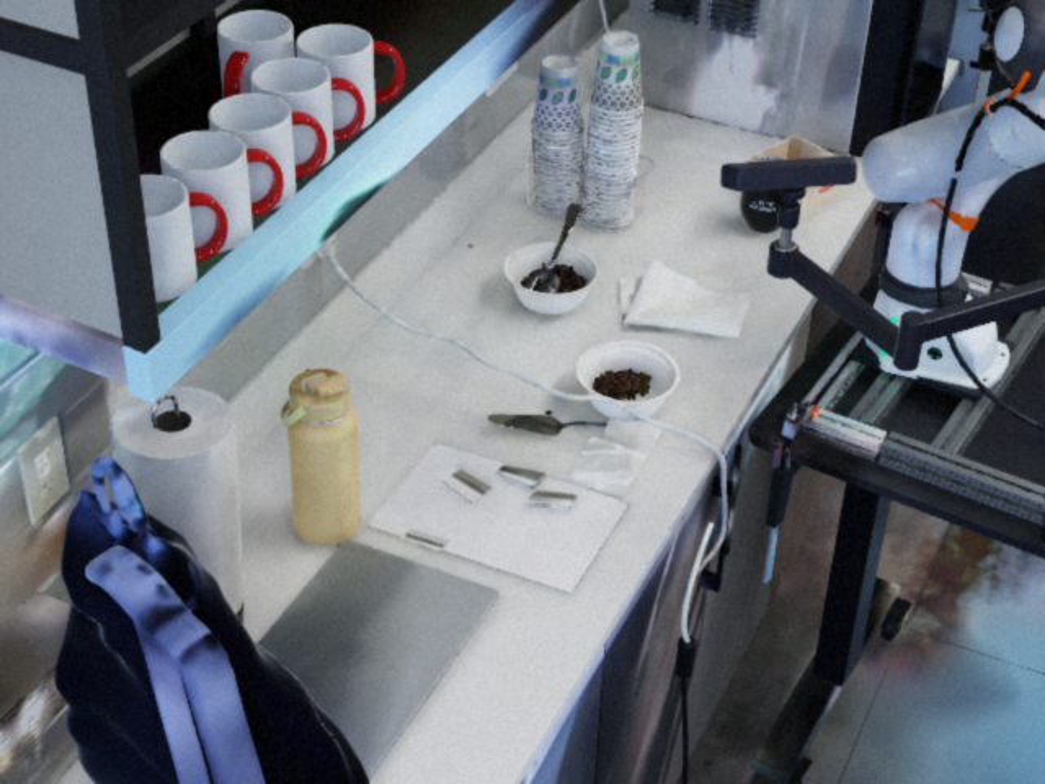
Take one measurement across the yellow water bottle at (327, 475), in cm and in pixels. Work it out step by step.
Actual span ≈ 9.0 cm
Opposite edges: (290, 478), (359, 474)
Apparent span = sqrt((359 - 290)^2 + (478 - 474)^2) = 69 px
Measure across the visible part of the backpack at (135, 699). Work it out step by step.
Actual span ≈ 23.0 cm
Opposite edges: (76, 748), (237, 617)
Apparent span = sqrt((237 - 76)^2 + (748 - 617)^2) = 208 px
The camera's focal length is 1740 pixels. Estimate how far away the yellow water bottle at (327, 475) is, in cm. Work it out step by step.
Depth = focal length * actual span / apparent span = 1740 * 9.0 / 69 = 227.0 cm
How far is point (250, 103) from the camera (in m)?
1.77
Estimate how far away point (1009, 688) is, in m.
3.33
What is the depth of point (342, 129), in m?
1.86
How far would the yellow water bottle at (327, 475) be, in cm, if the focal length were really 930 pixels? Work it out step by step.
Depth = focal length * actual span / apparent span = 930 * 9.0 / 69 = 121.3 cm
